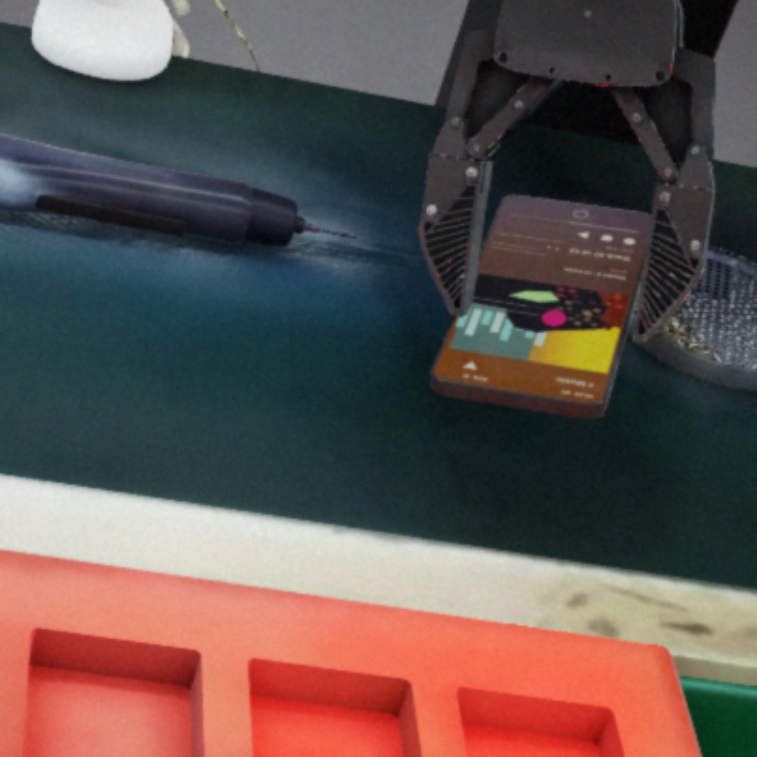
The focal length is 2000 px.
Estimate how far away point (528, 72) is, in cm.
85.8
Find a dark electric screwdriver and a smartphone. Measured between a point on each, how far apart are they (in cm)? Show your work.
Dark electric screwdriver: at (100, 183), depth: about 98.3 cm
Smartphone: at (541, 256), depth: about 94.3 cm
Gap in the image plane: about 21.5 cm
Depth gap = 98.3 - 94.3 = 4.0 cm
Distance = sqrt(gap in the image plane^2 + depth gap^2) = sqrt(21.5^2 + 4.0^2) = 21.9 cm
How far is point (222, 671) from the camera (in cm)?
75.4
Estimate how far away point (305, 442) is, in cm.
90.3
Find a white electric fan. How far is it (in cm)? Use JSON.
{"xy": [92, 19], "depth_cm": 113.8}
